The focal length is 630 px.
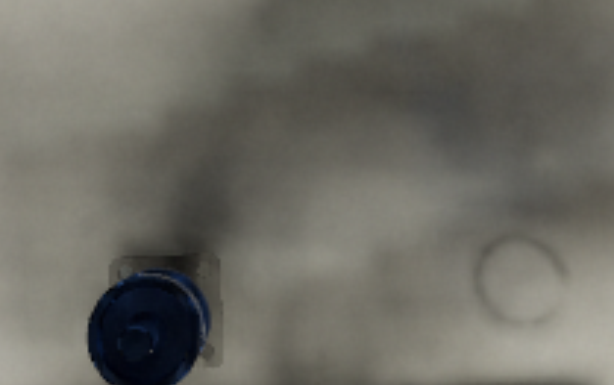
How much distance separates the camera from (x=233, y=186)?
10.4cm

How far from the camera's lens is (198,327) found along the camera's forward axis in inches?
2.97

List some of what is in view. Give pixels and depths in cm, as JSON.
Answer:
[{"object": "blue stepped cylinder", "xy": [139, 348], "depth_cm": 6.8}]

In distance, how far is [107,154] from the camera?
0.102m

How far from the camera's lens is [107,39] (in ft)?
0.340

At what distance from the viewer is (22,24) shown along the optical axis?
10.2 centimetres

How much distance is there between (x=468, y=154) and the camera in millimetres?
110

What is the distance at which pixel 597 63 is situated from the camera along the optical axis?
0.114m

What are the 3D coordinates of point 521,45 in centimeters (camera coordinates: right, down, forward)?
(3.6, -2.6, 11.3)

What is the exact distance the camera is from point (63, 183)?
0.330 feet
